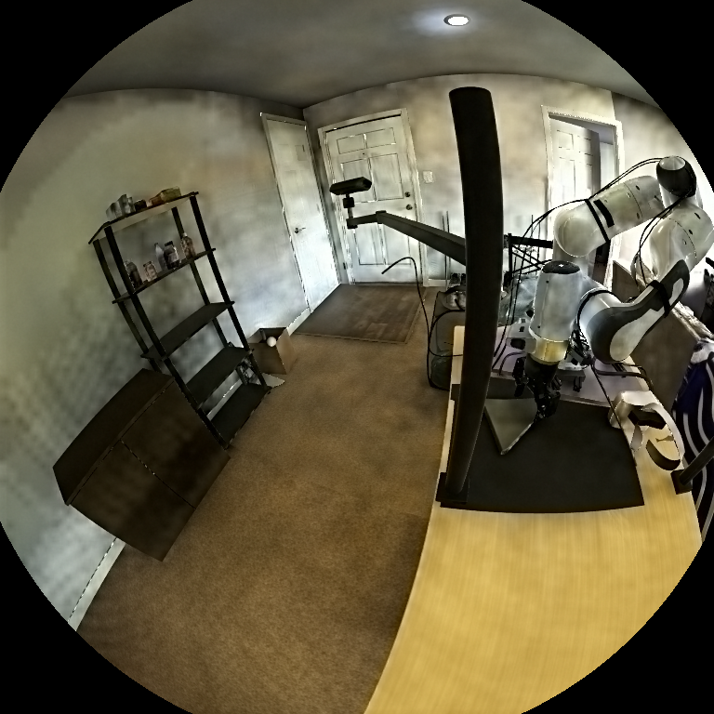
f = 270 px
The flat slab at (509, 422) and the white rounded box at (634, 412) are 326 millimeters apart.
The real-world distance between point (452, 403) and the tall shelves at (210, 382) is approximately 1435 millimeters.
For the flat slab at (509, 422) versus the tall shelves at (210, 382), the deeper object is the tall shelves.
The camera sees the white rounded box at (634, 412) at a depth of 369 millimeters.
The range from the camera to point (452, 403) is 631 millimeters.
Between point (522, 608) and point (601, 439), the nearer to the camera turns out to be point (522, 608).
